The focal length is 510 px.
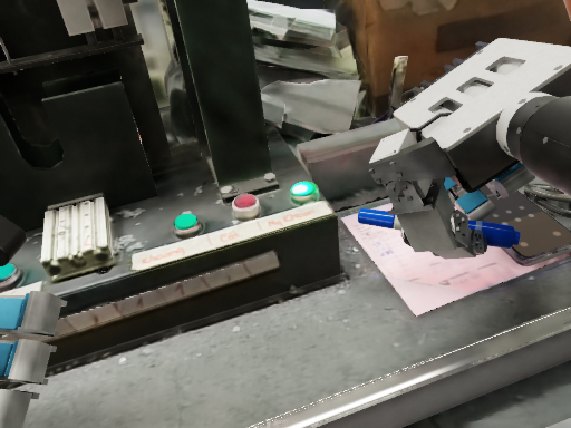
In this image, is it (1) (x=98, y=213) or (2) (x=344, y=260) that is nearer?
(1) (x=98, y=213)

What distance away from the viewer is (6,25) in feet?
1.57

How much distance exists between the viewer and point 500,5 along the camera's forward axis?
643 mm

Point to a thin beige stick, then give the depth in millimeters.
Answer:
[398, 66], 595 millimeters

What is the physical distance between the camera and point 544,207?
57.9 centimetres

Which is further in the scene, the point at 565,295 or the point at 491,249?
the point at 491,249

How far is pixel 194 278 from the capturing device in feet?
1.56

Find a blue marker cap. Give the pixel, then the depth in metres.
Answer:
(381, 220), 0.468 metres

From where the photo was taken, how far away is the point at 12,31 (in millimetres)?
482

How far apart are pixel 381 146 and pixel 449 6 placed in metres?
0.37

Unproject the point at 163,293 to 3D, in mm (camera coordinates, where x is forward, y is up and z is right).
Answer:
(473, -74, -114)

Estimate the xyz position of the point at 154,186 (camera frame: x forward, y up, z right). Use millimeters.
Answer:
(537, 29, -139)

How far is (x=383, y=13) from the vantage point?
0.62 metres

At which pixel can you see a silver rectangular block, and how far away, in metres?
(84, 244), 0.453 metres

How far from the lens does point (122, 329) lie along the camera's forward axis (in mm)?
483

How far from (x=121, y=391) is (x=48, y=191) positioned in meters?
0.21

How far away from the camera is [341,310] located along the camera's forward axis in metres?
0.50

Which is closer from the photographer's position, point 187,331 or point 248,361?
point 248,361

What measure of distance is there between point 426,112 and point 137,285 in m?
0.29

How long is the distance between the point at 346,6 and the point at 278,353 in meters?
0.45
